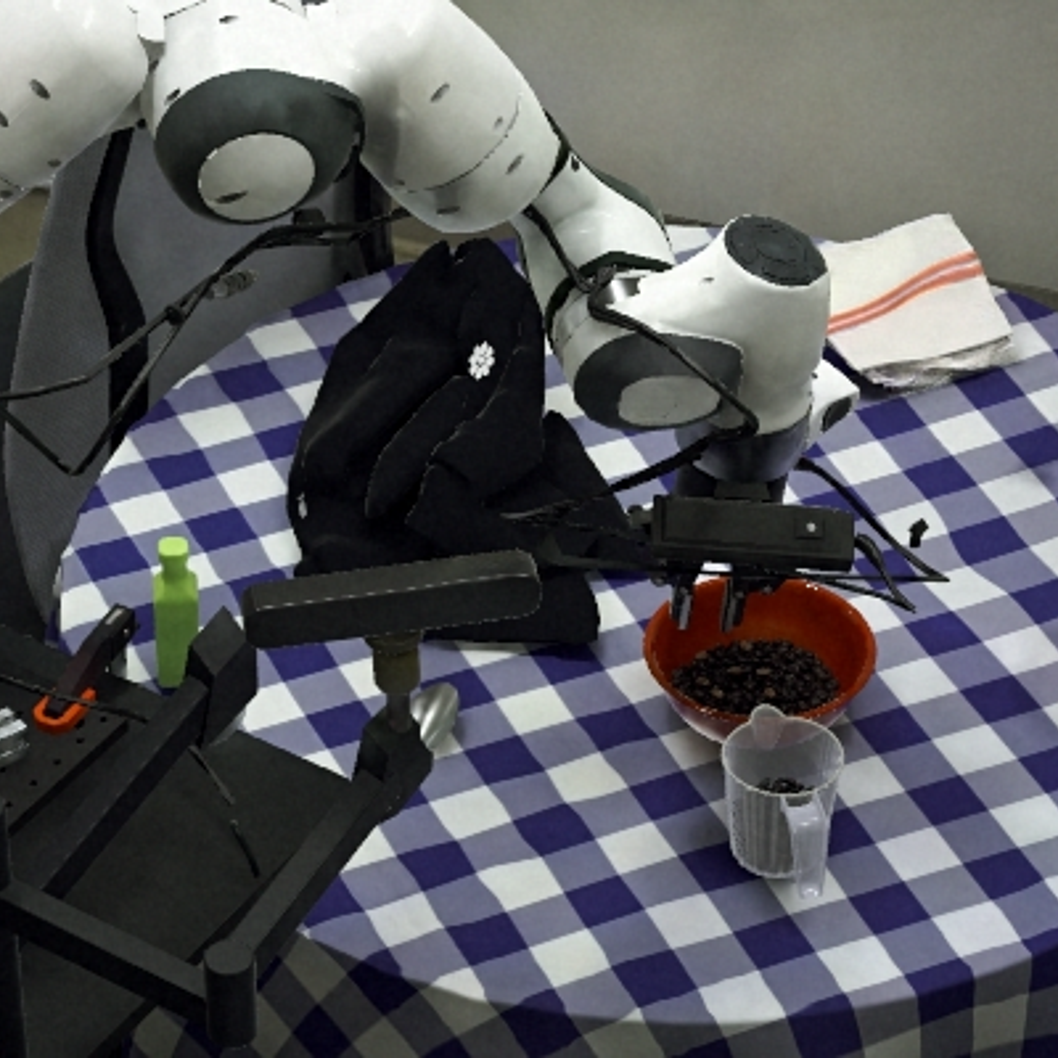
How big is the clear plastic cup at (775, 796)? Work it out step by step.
True size ≈ 10.9 cm
Edges: (763, 875), (789, 717)
Size in the image = √((789 − 763)² + (875 − 717)²) = 160 px
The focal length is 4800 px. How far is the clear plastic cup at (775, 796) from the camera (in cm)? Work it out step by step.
Depth = focal length × true size ÷ size in the image = 4800 × 10.9 ÷ 160 = 327.0 cm
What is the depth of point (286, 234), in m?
2.92
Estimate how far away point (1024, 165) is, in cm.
482.7
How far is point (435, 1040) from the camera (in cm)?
323.6
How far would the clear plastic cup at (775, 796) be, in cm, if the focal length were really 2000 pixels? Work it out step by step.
Depth = focal length × true size ÷ size in the image = 2000 × 10.9 ÷ 160 = 136.2 cm
